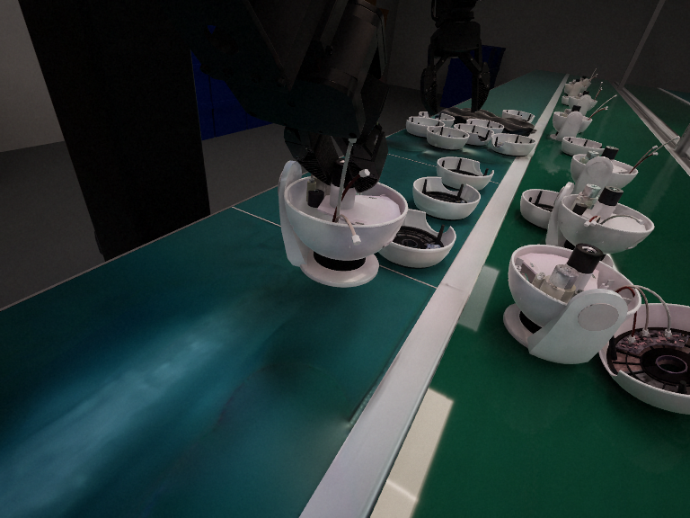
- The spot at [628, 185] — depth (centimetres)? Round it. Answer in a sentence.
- Its depth is about 89 cm.
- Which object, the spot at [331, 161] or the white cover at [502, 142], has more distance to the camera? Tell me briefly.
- The white cover at [502, 142], I'd say.
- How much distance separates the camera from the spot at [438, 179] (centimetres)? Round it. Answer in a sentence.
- The camera is 69 cm from the spot at [438, 179].
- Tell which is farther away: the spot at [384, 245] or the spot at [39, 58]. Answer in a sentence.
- The spot at [39, 58], it's more distant.
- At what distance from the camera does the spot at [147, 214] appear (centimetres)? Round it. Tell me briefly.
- Depth: 58 cm.
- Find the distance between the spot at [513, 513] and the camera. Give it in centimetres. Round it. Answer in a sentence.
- It's roughly 25 cm from the lens.
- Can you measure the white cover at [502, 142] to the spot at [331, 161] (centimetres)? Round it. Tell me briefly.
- Straight line: 92 cm.
